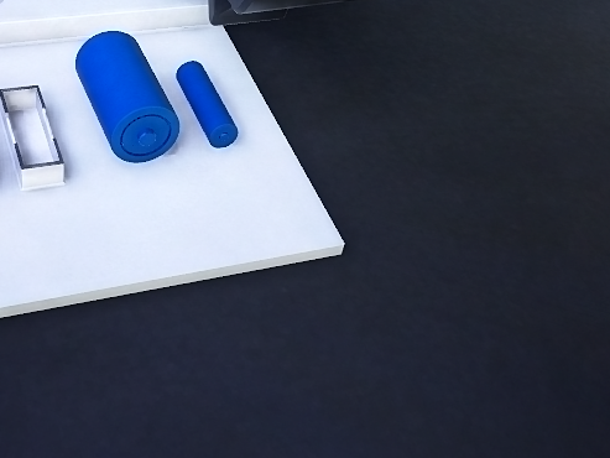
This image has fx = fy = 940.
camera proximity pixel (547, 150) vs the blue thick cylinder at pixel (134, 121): the blue thick cylinder at pixel (134, 121)
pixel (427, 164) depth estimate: 0.473 m
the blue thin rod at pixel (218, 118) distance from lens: 0.435 m
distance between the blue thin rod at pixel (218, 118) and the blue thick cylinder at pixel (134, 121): 0.045 m
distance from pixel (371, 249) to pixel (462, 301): 0.046 m
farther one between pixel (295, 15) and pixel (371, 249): pixel (295, 15)
